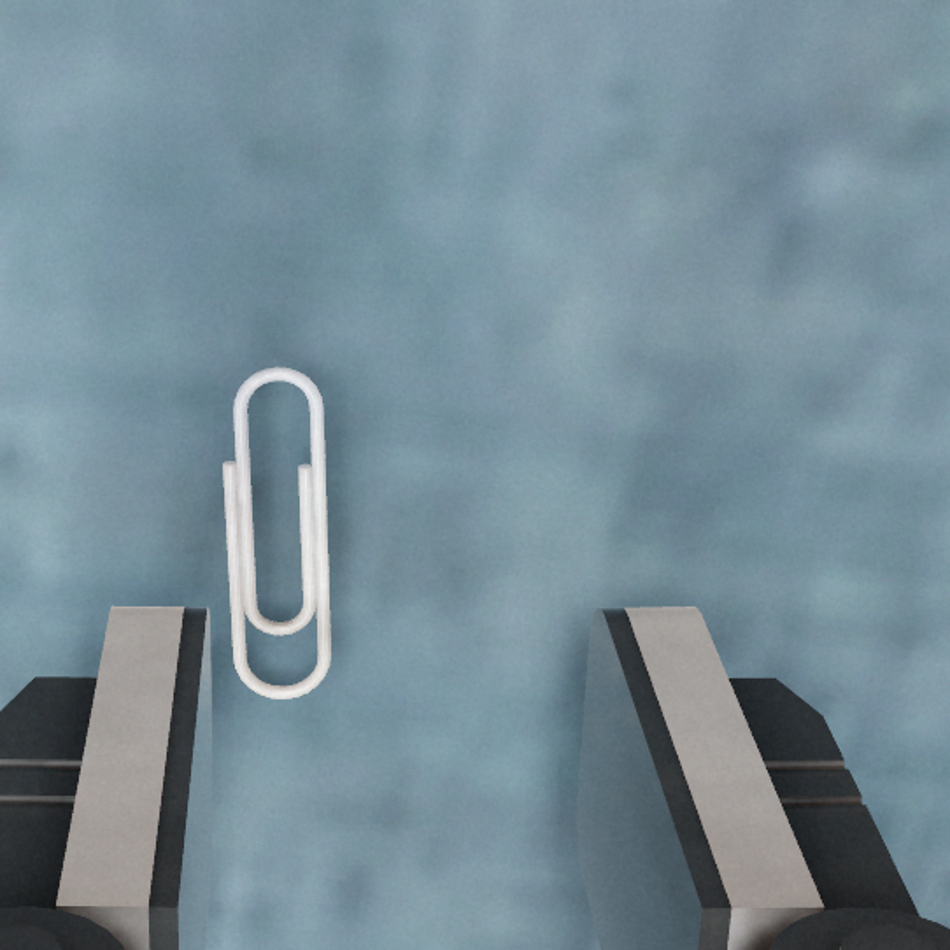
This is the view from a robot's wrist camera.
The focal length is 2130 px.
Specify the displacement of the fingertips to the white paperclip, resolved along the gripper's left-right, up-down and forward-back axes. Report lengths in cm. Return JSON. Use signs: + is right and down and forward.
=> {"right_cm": -1.1, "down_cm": -0.7, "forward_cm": 1.9}
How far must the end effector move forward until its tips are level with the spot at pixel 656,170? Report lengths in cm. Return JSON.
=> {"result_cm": 2.1}
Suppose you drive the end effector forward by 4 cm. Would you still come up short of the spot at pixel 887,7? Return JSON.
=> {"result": false}
